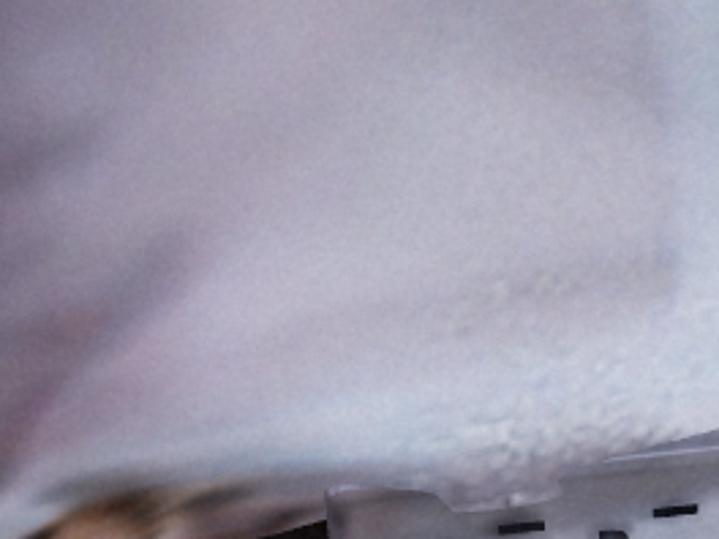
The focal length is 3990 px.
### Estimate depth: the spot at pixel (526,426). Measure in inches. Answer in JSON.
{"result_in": 29.4}

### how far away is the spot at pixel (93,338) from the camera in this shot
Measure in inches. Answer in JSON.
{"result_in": 27.3}

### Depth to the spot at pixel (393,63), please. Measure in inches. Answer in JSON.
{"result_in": 27.5}

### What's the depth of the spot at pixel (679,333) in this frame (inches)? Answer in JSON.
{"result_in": 29.3}

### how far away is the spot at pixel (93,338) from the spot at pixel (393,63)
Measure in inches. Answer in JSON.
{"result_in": 2.8}

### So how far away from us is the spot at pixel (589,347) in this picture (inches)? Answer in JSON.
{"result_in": 29.2}

